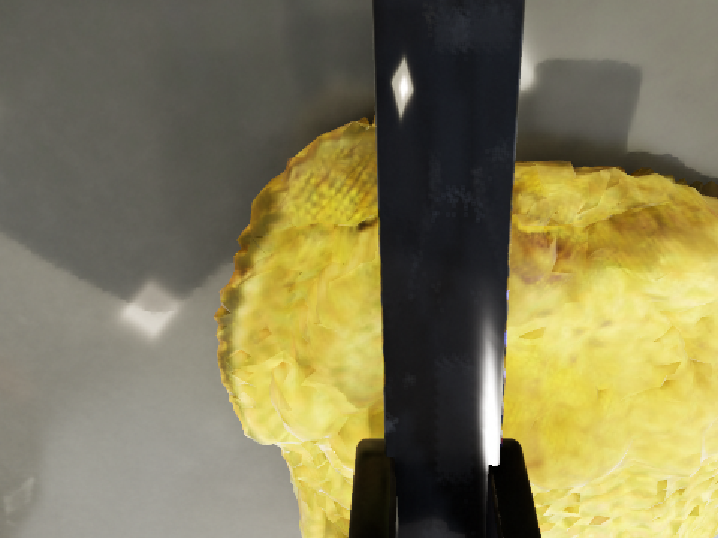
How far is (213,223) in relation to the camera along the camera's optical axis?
0.16 meters

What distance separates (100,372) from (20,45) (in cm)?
10.9

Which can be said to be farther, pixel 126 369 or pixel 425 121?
pixel 126 369

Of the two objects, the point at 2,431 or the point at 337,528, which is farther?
the point at 2,431

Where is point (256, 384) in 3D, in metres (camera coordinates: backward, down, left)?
(-0.132, 0.028, 0.024)

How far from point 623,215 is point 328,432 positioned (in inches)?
3.50

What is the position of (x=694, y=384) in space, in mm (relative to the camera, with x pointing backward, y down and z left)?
(-135, 30, -88)

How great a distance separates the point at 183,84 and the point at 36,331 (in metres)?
0.10

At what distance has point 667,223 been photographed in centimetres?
12.2

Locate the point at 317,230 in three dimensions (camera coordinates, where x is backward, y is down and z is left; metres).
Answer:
(-0.120, -0.008, 0.009)

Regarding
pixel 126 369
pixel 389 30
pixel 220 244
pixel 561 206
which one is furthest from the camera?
pixel 126 369

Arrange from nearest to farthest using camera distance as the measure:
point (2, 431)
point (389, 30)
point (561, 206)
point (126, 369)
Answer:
1. point (389, 30)
2. point (561, 206)
3. point (126, 369)
4. point (2, 431)

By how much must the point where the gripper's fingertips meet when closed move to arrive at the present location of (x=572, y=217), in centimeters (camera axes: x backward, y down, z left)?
(-1.8, -5.1, -3.4)

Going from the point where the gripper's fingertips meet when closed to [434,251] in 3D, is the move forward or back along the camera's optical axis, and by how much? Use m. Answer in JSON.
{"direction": "back", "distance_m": 0.023}

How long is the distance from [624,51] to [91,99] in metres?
0.13

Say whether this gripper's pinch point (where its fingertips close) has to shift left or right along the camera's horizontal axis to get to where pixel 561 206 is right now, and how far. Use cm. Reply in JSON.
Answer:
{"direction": "right", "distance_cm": 3.2}

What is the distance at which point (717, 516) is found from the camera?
0.17m

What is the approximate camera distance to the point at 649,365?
0.446 ft

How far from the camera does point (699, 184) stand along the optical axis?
13.9 cm

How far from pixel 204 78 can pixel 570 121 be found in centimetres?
9.1

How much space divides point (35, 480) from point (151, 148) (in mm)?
170

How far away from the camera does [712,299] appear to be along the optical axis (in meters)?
0.12

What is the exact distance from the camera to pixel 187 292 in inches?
6.81

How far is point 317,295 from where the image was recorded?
116 mm

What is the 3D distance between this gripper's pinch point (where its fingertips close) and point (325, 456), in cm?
6.4

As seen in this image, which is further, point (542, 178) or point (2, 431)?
point (2, 431)

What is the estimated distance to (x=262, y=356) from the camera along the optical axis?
0.13m
